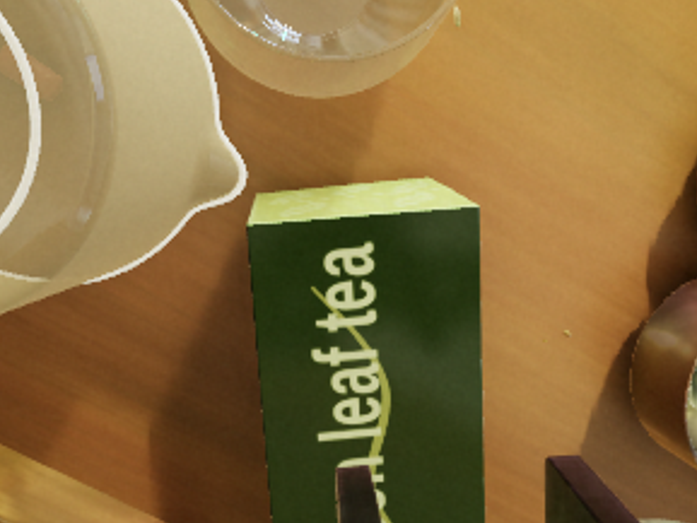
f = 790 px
### From where this photo was taken, how far away is the point at (461, 271)? Answer in inches.
9.1 inches

### How much distance separates the camera from the point at (510, 437)? Answer in inches.
13.0 inches

### I'd like to know which is nearer the camera: the point at (350, 160) or the point at (302, 476).
the point at (302, 476)

### how about the point at (490, 68), is it farther than 7 inches from the camera
Answer yes or no.
yes

### How much more remote from the camera is the point at (30, 326) than the point at (268, 451)? Answer in inches.
2.8 inches

